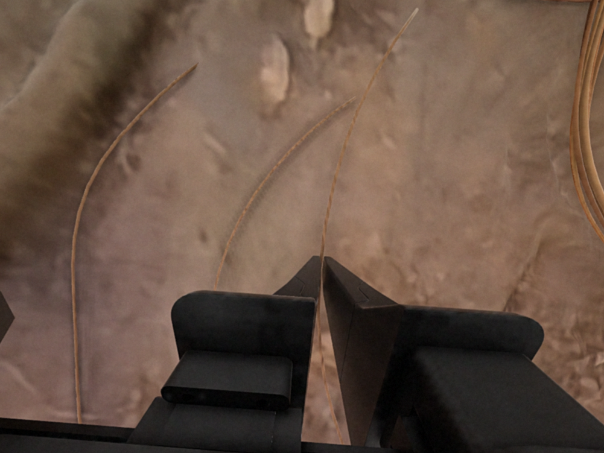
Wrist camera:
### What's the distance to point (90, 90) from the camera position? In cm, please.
14.9 cm

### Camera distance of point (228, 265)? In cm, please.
17.3 cm

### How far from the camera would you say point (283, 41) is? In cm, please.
15.0 cm

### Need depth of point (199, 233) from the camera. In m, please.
0.173 m

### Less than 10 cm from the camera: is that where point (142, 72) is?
No

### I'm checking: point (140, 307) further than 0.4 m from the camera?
No

